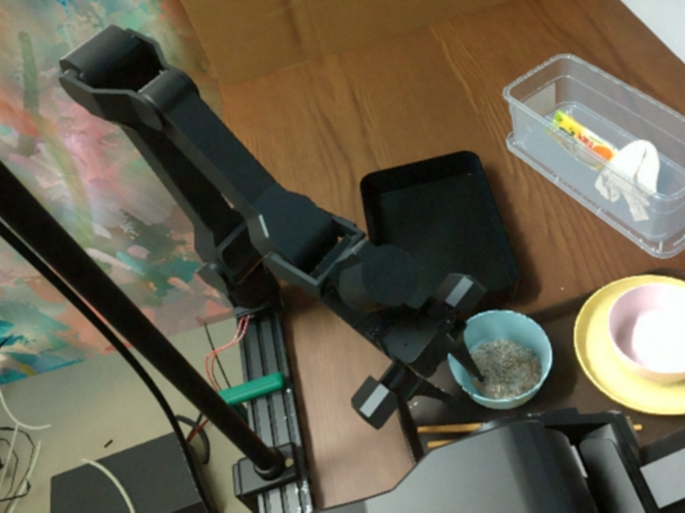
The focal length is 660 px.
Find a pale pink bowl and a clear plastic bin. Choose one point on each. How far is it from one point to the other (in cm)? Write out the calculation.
Pale pink bowl: pixel (675, 343), depth: about 77.3 cm
Clear plastic bin: pixel (571, 76), depth: about 101.4 cm
Offset in the image plane: about 38.6 cm
Depth offset = 101.4 - 77.3 = 24.1 cm
Total distance = sqrt(offset in the image plane^2 + depth offset^2) = sqrt(38.6^2 + 24.1^2) = 45.5 cm
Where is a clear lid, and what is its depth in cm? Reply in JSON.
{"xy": [679, 238], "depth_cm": 87.1}
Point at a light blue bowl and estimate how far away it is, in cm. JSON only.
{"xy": [508, 325], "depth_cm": 80.5}
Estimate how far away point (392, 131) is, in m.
1.12
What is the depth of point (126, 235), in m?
1.58
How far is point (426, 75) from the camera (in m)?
1.21
